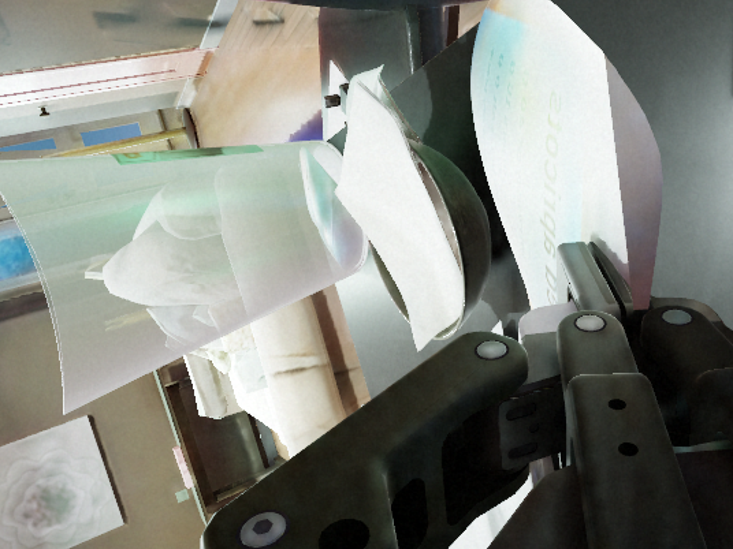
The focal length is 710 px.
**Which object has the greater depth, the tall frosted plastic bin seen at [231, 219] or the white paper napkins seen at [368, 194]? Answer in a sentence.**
Of the pair the tall frosted plastic bin seen at [231, 219] and the white paper napkins seen at [368, 194], the one farther out is the tall frosted plastic bin.

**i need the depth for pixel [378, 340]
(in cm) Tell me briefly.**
The distance between the lens and pixel [378, 340] is 88.5 centimetres.

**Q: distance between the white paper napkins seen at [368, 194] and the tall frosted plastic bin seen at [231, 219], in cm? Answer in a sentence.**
Between the white paper napkins seen at [368, 194] and the tall frosted plastic bin seen at [231, 219], the distance is 18.3 centimetres.

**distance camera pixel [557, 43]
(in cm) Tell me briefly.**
The distance between the lens and pixel [557, 43] is 17.1 centimetres.

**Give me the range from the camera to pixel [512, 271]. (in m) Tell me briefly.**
Pixel [512, 271] appears at a camera distance of 0.551 metres.

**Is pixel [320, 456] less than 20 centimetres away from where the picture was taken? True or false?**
true

